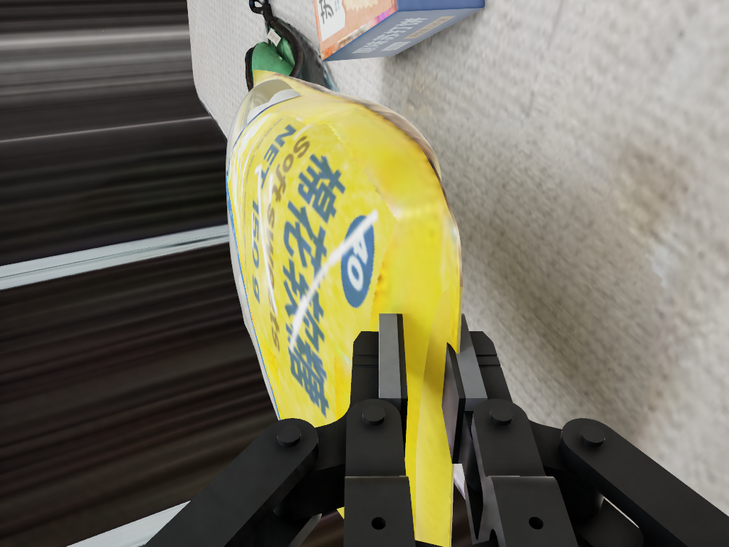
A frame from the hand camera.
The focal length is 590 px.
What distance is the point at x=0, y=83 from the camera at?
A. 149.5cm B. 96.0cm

B. 96.0cm

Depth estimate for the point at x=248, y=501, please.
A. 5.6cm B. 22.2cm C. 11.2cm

C. 11.2cm

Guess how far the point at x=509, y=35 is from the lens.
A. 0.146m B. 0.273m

B. 0.273m

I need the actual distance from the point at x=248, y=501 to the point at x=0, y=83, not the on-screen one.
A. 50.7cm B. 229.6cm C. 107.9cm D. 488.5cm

C. 107.9cm

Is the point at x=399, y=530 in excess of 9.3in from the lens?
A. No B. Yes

A. No

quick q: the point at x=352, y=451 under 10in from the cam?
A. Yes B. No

A. Yes

